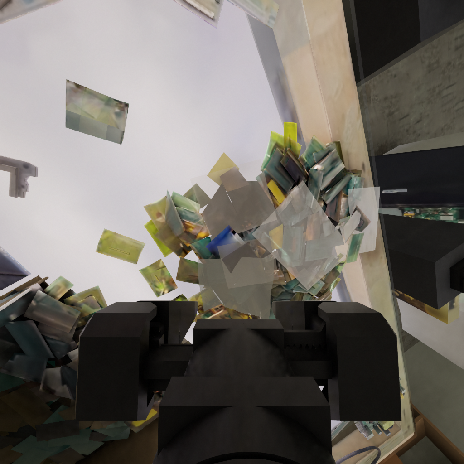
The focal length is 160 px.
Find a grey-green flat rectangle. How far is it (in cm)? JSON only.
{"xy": [110, 111], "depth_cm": 14.7}
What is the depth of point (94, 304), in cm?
17.0
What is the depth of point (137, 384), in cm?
8.9
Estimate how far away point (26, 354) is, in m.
0.15
